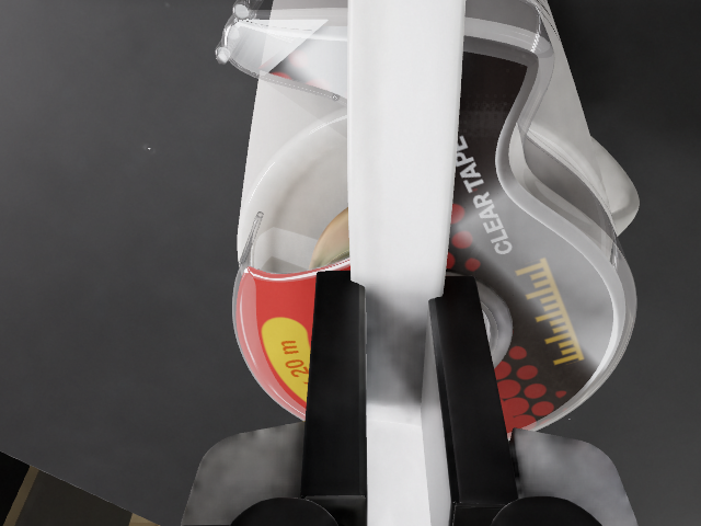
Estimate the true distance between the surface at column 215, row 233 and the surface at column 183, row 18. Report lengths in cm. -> Just about 8.8 cm.
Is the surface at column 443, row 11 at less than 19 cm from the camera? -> Yes.
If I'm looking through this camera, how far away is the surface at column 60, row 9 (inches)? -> 9.1 in from the camera.
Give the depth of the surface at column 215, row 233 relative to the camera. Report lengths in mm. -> About 287 mm.
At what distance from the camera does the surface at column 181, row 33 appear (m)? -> 0.236 m or so.
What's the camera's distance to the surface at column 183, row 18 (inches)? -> The camera is 9.2 in from the surface at column 183, row 18.
